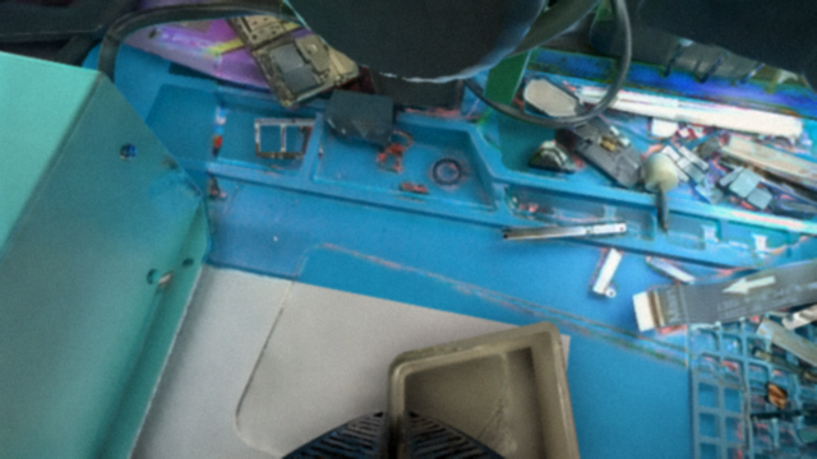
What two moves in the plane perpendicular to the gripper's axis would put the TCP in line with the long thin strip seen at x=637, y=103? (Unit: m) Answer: 0.103 m right, then 0.102 m up
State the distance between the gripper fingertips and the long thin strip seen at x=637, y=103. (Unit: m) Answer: 0.165 m
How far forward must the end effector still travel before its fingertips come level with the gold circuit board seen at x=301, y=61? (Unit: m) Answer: 0.083 m
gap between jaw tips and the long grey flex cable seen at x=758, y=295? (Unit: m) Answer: 0.140 m
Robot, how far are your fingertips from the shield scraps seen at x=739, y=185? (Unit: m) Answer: 0.162 m
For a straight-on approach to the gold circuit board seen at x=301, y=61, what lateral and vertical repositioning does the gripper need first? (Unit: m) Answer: 0.043 m left, then 0.120 m up
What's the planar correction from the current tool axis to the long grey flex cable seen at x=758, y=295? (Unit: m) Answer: 0.133 m right, then 0.030 m up
